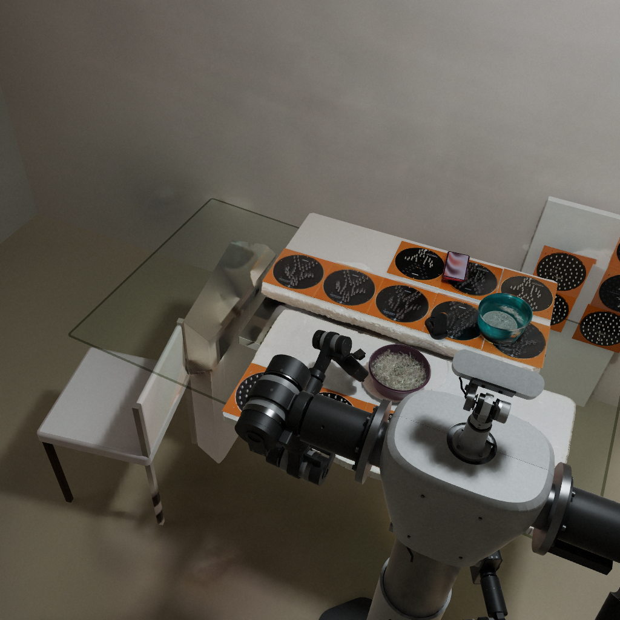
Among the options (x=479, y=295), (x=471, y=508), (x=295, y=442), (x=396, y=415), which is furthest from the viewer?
(x=479, y=295)

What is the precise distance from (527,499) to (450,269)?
1.424m

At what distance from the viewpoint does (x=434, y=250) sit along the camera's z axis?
2.578 metres

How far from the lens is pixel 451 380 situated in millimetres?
2151

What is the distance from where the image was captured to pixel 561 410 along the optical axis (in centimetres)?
208.7

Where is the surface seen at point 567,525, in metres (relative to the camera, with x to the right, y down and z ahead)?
(0.463, 0.387, 1.196)

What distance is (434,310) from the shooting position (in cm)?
234.6

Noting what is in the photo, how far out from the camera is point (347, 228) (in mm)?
2655

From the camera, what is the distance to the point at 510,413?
206.9 cm

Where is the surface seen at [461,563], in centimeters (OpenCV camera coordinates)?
(29.8, 50.0, 131.3)

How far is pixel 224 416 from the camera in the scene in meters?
2.009

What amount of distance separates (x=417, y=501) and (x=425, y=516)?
0.146 ft

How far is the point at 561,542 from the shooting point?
49.40 inches

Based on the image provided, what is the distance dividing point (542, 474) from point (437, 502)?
0.191 metres

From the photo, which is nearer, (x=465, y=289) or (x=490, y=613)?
(x=490, y=613)

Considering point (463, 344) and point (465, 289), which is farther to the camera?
point (465, 289)

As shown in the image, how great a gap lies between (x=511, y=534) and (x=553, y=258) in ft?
5.770
